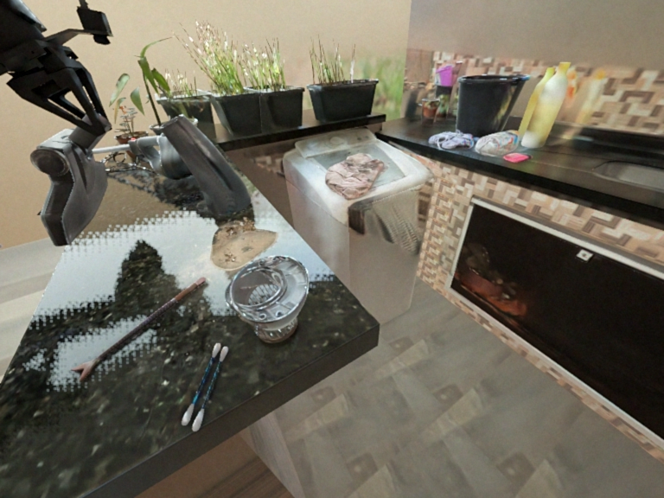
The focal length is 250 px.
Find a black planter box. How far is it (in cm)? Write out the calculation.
Position in the image: (347, 103)
Endpoints: (312, 104), (374, 97)
Size in the image = √((374 − 312)² + (104 − 97)²) = 62 px
True size ≈ 31.8 cm
Distance from the camera = focal length × true size ÷ size in the image = 250 × 31.8 ÷ 62 = 128.2 cm
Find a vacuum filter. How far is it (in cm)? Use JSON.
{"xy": [278, 309], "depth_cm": 23.6}
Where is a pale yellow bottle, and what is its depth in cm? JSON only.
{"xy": [549, 93], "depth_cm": 99.8}
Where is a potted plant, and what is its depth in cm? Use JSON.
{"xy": [144, 65], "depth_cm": 74.3}
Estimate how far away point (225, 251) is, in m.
0.415
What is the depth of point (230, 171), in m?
0.489
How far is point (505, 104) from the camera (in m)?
1.077
